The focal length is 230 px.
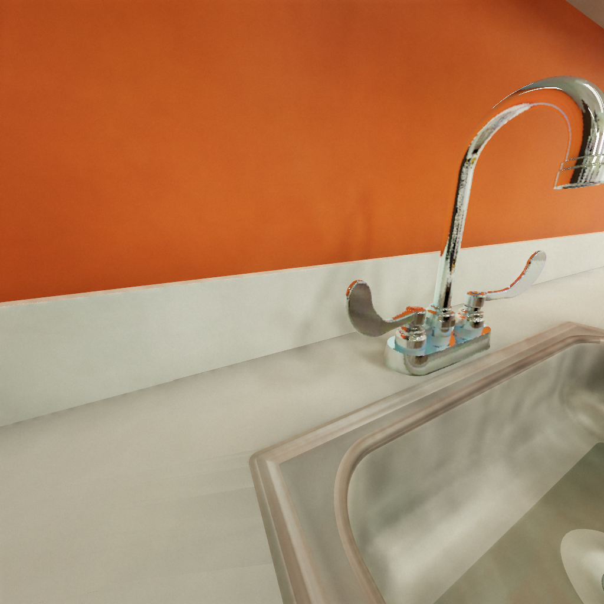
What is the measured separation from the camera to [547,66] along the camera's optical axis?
38.4 cm

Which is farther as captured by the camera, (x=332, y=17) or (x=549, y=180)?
(x=549, y=180)

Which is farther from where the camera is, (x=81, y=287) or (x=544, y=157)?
(x=544, y=157)

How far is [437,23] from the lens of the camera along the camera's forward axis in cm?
28.2

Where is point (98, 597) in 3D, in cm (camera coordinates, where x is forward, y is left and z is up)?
(10.1, 9.0, -13.0)

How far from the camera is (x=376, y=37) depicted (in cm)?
25.6

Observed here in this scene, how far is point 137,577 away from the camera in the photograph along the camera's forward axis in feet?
0.349

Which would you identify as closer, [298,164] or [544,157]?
[298,164]

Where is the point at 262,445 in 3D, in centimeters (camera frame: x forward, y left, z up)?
(16.9, 2.9, -10.5)

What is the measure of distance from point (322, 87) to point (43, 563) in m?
0.412

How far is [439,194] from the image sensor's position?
0.360 m

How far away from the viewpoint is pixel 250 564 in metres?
0.109

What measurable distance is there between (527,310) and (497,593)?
0.383 metres

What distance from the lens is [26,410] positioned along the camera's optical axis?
0.656 feet

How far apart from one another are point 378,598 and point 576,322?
458 millimetres

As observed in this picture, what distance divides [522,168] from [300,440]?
1.980 ft

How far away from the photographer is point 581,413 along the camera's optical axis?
30.5 cm

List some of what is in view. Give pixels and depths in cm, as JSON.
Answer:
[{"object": "faucet handle", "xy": [357, 291], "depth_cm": 17.7}, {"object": "faucet spout", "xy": [579, 157], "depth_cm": 14.3}]
